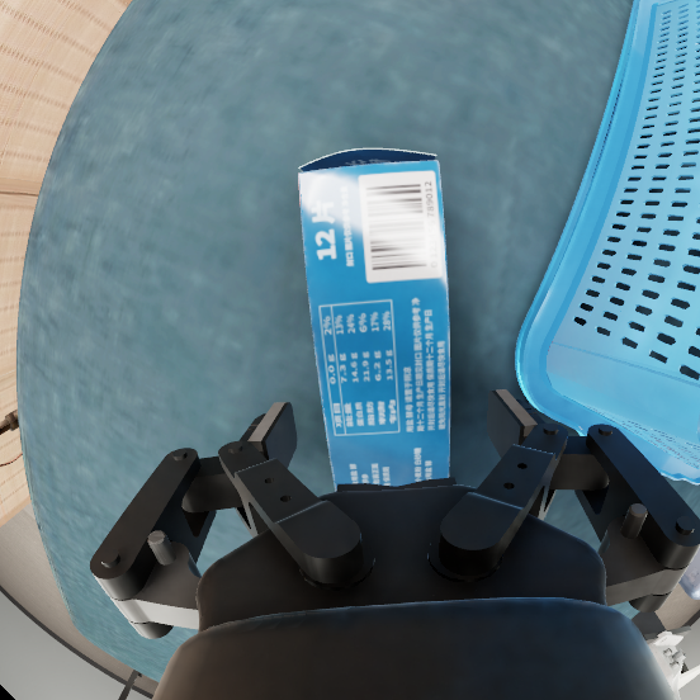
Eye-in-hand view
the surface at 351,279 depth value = 0.11 m
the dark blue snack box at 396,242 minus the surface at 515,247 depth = -0.04 m
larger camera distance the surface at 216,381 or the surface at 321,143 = the surface at 216,381
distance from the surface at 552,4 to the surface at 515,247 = 0.17 m
